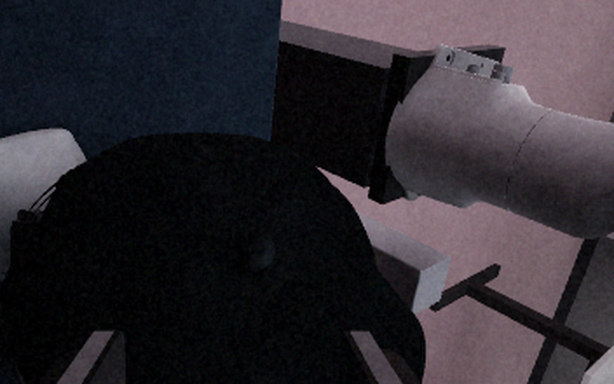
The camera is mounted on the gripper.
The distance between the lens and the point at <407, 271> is 825 mm.
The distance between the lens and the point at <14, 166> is 356 mm.
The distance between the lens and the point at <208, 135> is 278 mm.
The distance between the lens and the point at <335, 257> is 247 mm.
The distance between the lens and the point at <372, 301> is 262 mm.
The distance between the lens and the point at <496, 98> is 607 mm.
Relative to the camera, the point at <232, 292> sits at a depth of 225 mm.
